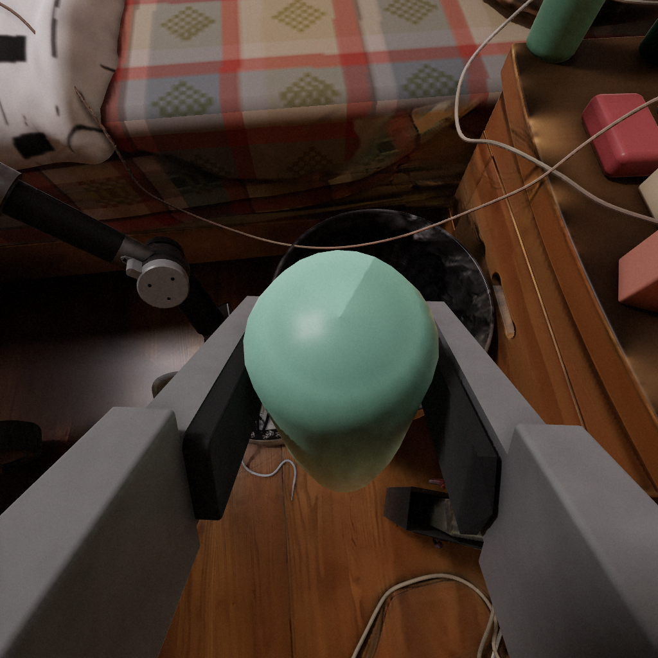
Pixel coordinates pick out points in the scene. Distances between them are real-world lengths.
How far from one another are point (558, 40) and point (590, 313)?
27.7 centimetres

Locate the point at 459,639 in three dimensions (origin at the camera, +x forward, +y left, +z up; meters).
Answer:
(0.587, -0.204, -0.483)

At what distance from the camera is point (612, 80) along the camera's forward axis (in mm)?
375

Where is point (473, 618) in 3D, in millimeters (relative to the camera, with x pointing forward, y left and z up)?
(597, -229, -459)

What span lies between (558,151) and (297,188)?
13.51 inches

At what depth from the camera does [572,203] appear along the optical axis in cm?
31.8

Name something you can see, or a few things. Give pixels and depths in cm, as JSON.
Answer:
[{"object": "tall mint tube", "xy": [351, 382], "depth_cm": 4.1}, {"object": "mint green flask", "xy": [551, 25], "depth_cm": 35.8}, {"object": "white charging cable", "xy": [491, 36], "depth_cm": 43.0}]

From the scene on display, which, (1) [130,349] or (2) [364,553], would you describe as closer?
(2) [364,553]

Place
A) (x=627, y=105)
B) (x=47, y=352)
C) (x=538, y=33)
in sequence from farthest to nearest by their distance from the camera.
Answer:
(x=47, y=352), (x=538, y=33), (x=627, y=105)

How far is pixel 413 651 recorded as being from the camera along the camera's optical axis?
1.906 feet

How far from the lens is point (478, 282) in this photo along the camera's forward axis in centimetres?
49.2

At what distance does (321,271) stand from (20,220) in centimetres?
42.2

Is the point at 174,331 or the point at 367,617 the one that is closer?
the point at 367,617

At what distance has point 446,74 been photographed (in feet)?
1.52

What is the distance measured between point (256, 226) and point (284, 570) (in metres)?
0.57

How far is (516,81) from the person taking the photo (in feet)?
1.24

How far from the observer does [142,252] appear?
40.1 cm

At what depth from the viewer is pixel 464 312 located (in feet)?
1.69
